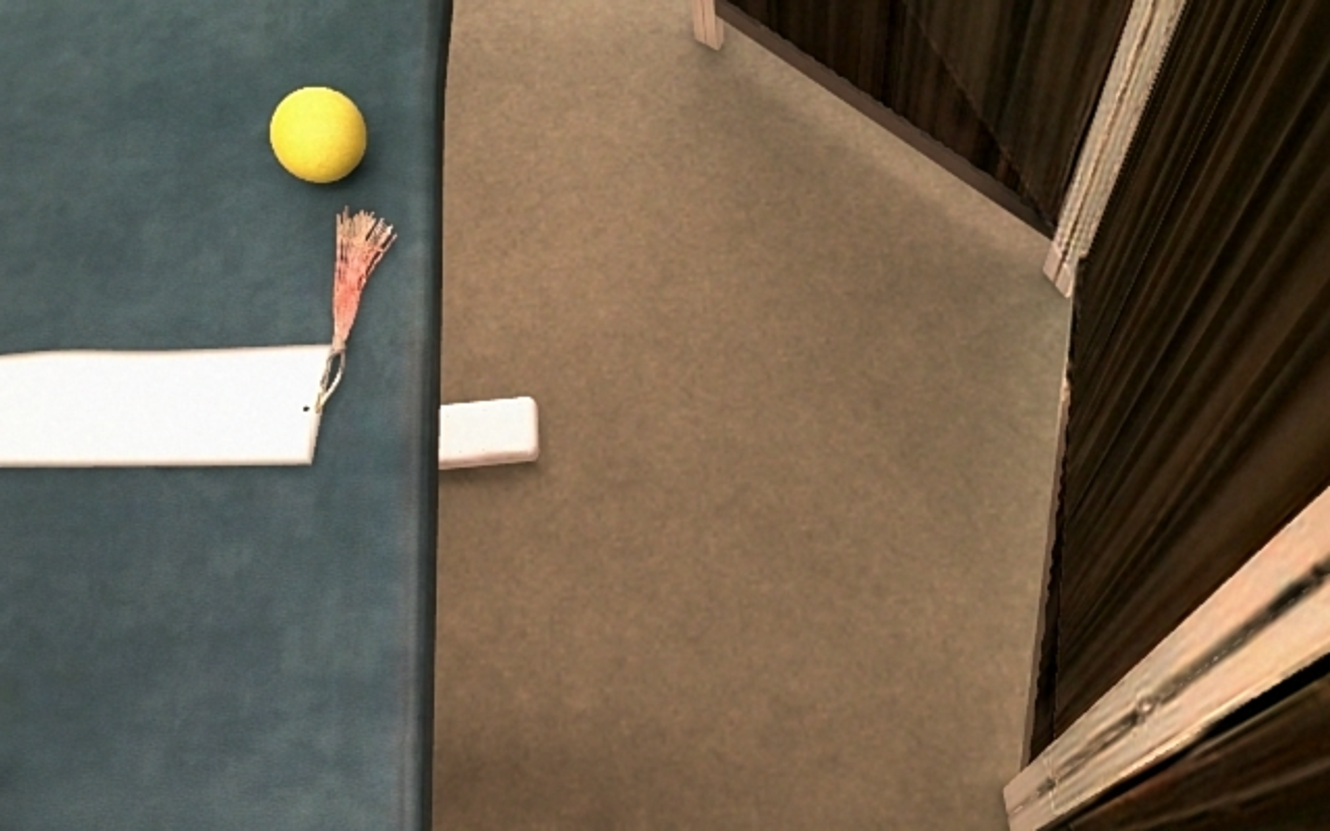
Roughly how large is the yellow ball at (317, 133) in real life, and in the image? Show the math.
Real size ≈ 5.2 cm
Endpoints: (317, 87), (317, 182)
Size in pixels = 182 − 87 = 95 px
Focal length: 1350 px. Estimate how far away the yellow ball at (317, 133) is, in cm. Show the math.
Depth = focal length × real size ÷ size in pixels = 1350 × 5.2 ÷ 95 = 73.9 cm
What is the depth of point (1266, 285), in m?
0.68
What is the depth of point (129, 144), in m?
0.81
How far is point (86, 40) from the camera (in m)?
0.84
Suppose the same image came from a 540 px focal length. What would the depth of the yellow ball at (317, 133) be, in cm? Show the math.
Depth = focal length × real size ÷ size in pixels = 540 × 5.2 ÷ 95 = 29.6 cm
